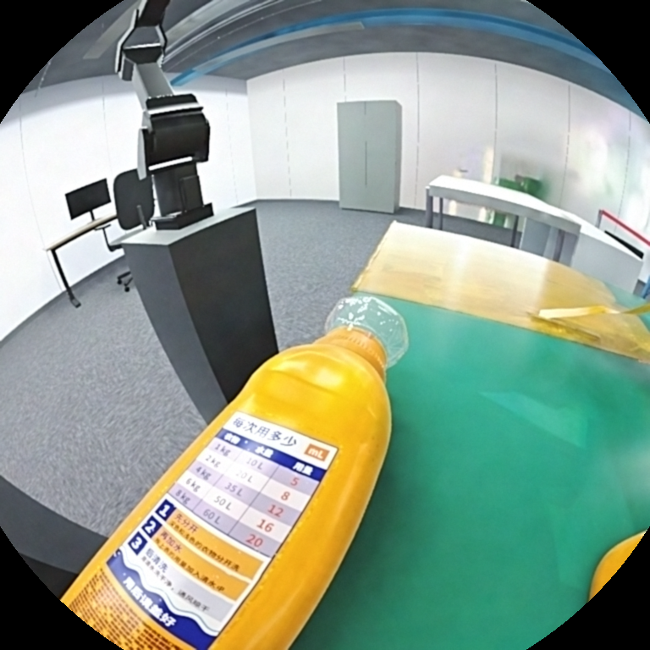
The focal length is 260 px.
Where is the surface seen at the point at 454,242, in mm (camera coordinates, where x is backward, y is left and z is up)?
(-482, -269, 171)

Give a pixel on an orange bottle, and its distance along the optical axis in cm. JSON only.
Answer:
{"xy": [314, 410], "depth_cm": 11.2}

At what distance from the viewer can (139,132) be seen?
0.599 ft

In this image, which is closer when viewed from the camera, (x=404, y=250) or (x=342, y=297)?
(x=404, y=250)

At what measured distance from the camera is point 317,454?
98 millimetres

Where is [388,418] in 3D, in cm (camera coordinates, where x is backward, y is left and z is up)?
(-12.0, -3.1, -4.5)

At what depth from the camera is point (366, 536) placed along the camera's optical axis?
112 mm

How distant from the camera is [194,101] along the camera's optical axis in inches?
7.93

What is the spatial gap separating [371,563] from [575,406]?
0.220 m

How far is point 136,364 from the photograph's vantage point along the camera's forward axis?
1.264 metres

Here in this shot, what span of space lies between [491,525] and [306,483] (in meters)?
0.123

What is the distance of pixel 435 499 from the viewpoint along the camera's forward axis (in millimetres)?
125

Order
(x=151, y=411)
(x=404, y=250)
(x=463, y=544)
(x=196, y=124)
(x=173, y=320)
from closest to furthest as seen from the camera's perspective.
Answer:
(x=463, y=544)
(x=196, y=124)
(x=173, y=320)
(x=404, y=250)
(x=151, y=411)

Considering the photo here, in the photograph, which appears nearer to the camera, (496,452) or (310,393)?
(310,393)

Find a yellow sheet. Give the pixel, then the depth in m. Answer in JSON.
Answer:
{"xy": [533, 286], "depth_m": 0.333}

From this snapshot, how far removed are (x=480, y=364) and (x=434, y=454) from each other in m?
0.107

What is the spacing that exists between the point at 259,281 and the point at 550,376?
382 mm

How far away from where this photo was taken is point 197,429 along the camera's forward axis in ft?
3.132

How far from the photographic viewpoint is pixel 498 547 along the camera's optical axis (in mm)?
90
